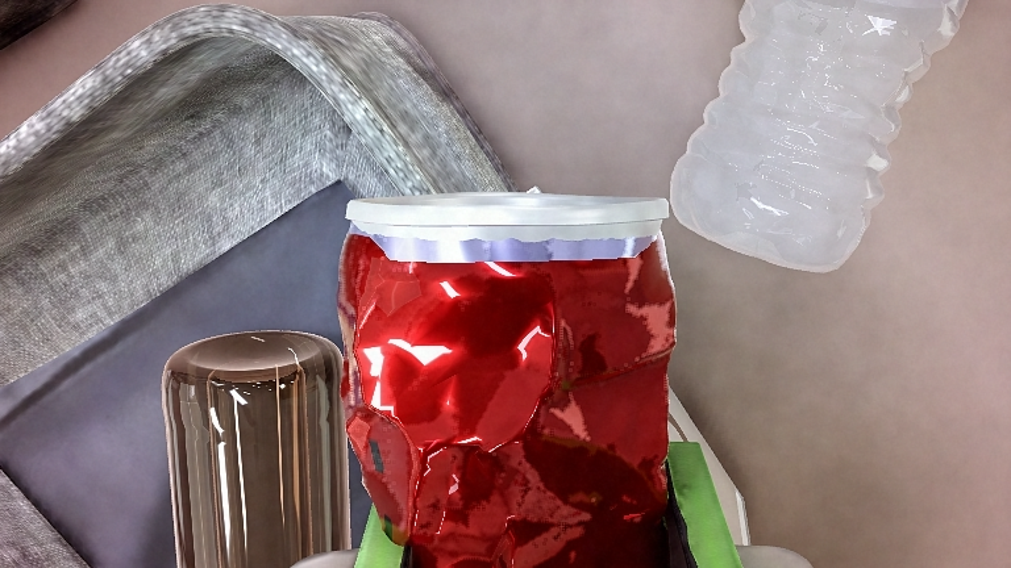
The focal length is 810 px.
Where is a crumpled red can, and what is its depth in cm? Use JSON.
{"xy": [507, 434], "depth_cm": 11.0}
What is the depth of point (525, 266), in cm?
10.5
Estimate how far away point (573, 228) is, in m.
0.105
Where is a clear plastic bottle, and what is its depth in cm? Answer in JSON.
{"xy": [831, 67], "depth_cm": 19.8}
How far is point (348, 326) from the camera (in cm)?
12.0
